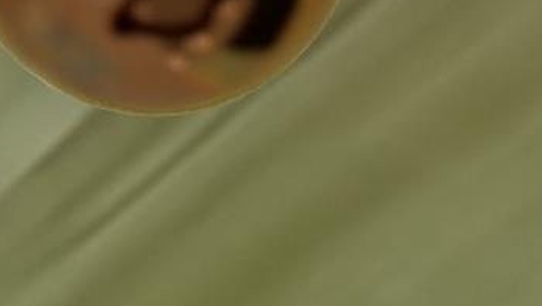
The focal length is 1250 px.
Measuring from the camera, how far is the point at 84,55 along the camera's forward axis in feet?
0.433

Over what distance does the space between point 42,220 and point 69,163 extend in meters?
0.015

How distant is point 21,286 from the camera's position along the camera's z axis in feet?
0.752

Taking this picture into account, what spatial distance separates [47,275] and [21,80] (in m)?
0.044

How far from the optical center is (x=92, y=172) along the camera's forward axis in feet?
0.683

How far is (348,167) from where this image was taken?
7.85 inches

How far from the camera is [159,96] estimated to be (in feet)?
0.450

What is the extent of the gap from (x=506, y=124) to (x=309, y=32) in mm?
59

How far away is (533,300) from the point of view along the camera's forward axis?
213mm

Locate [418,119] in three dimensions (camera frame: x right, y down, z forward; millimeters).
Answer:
(22, -5, 191)

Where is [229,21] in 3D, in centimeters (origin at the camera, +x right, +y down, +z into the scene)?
(-0.4, -1.4, 13.0)

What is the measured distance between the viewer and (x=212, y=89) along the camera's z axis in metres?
0.138

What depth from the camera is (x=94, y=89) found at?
13.7 centimetres

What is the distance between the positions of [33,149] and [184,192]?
0.026 metres

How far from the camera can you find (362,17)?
0.181 metres

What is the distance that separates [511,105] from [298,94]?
32 mm

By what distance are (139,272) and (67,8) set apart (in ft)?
0.331

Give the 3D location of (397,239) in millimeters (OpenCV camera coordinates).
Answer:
(21, 14, 208)
